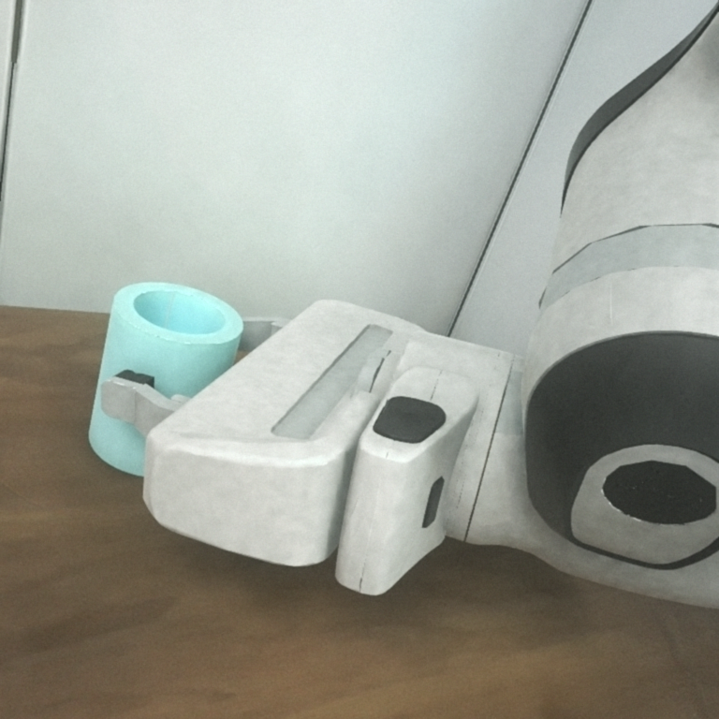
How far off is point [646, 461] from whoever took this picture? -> Roughly 20.4cm
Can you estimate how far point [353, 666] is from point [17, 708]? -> Roughly 12.7cm
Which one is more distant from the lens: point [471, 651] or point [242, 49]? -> Point [242, 49]
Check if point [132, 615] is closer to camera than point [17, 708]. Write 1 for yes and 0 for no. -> 0
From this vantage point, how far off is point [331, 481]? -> Roughly 25.2cm
